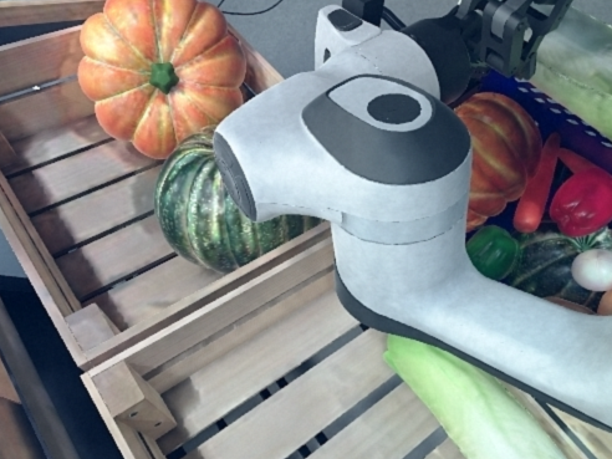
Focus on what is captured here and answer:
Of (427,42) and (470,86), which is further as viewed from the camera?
(470,86)

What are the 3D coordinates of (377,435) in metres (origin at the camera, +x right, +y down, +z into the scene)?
(0.079, 0.227, 0.591)

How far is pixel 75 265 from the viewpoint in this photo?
2.163 ft

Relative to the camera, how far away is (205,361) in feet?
1.961

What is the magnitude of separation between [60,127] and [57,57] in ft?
0.370

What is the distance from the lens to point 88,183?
2.403ft

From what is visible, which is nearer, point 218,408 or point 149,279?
point 218,408

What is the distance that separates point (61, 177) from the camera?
73.2 centimetres

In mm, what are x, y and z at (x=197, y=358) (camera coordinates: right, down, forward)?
(-115, 137, 574)

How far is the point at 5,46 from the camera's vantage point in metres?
0.656

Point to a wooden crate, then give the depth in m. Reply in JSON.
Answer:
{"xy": [311, 326], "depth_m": 0.656}

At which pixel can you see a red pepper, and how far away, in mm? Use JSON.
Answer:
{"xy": [569, 209], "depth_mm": 725}

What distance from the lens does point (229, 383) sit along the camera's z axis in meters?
0.601

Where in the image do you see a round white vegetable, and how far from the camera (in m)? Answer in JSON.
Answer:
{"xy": [606, 268], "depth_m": 0.700}

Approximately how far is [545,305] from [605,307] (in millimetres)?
431

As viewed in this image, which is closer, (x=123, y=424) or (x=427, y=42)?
(x=427, y=42)

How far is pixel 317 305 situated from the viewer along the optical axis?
673mm

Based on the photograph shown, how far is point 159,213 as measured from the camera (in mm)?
587

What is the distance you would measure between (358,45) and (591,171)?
0.482 m

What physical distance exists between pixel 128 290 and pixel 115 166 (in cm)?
20.0
